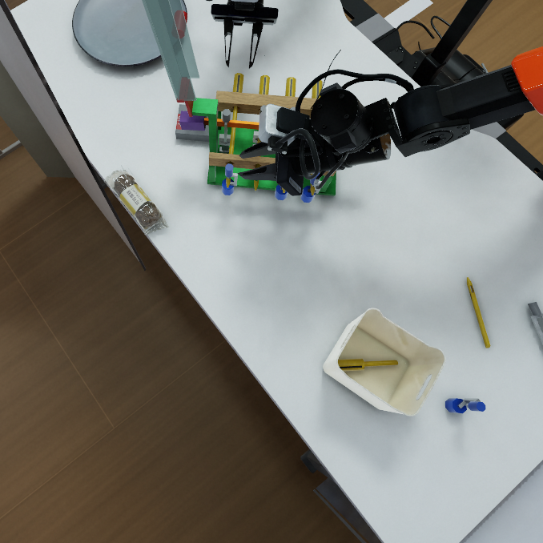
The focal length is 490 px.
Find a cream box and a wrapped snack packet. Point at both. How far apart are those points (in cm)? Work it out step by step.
Cream box: pixel (373, 333), depth ≈ 75.4 cm
Wrapped snack packet: pixel (147, 209), depth ≈ 81.8 cm
Gap across the image ≈ 40.3 cm
Depth gap = 81.8 − 75.4 = 6.4 cm
Distance = √(gap across the image² + depth gap²) = √(40.3² + 6.4²) = 40.8 cm
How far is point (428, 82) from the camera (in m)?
1.009
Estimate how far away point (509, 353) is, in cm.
75.6
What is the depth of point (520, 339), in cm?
76.3
